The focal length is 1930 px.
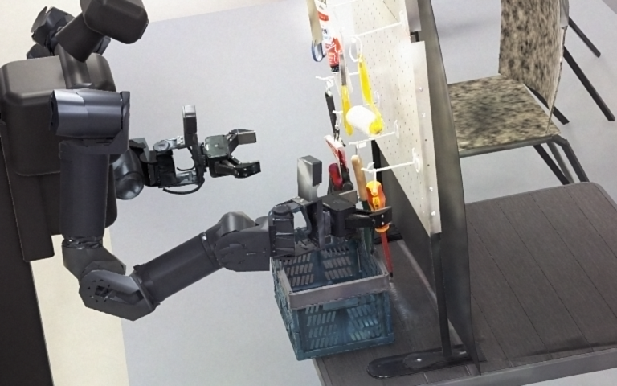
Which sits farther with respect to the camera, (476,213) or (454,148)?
(476,213)

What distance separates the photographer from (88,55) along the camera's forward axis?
3.65 m

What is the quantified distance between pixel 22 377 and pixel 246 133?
2.349 ft

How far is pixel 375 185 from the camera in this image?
141.03 inches

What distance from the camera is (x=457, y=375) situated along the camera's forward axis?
3651 millimetres

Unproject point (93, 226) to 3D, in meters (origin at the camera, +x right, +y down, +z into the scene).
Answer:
(-0.387, 0.060, 3.470)

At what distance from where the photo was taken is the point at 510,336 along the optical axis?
12.346ft

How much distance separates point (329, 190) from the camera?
12.928 feet

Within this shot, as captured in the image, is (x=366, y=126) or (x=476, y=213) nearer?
(x=366, y=126)

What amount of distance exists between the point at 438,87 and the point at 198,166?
27.60 inches

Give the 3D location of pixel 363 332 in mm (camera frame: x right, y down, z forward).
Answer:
(108, 273, 3779)

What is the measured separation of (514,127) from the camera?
18.032ft

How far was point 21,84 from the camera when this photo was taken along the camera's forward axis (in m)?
3.62

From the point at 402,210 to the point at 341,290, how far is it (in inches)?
18.61

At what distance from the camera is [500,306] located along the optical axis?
12.728 ft

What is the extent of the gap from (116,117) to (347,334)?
0.67 meters

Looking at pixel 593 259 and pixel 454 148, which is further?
pixel 593 259
